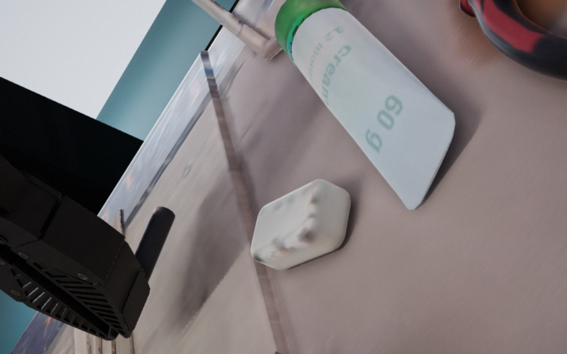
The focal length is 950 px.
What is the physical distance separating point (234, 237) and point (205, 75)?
0.540 ft

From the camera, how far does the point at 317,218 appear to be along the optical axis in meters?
0.368

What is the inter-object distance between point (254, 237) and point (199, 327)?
72 millimetres

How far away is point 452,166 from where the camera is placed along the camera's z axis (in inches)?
13.12

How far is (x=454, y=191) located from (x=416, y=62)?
77 millimetres

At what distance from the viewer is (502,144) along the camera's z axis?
0.314 meters

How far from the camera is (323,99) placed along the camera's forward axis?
39.0 centimetres

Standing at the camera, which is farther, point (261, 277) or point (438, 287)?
point (261, 277)

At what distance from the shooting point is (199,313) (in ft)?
1.504

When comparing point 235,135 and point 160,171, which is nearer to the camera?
point 235,135

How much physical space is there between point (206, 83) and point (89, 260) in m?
0.197

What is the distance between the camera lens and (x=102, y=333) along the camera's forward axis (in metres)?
0.461

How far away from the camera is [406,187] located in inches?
13.58

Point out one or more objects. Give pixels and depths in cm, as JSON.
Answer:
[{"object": "dark thin rod", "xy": [143, 253], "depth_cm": 48.0}, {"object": "white small block", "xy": [302, 233], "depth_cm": 37.0}]

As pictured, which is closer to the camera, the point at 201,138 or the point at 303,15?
the point at 303,15

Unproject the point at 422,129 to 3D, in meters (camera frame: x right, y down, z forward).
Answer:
(0.049, -0.017, 0.338)

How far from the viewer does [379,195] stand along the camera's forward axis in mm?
367

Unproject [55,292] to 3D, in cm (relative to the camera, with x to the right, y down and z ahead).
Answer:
(-10.7, 5.4, 44.5)
